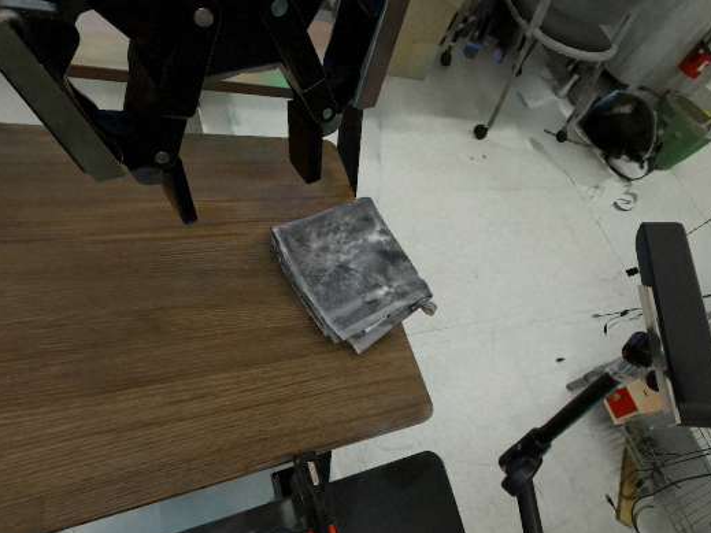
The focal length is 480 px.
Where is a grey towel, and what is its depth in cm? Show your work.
Position in the image: (359, 277)
Edge pixels: (315, 213), (388, 331)
Size in pixels = √((388 − 315)² + (331 − 213)²) = 139 px
Real size ≈ 17.7 cm
Distance from the camera = focal length × real size / size in pixels = 480 × 17.7 / 139 = 61.1 cm
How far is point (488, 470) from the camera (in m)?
1.371
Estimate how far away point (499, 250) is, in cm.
185.0
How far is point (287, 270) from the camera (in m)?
0.586
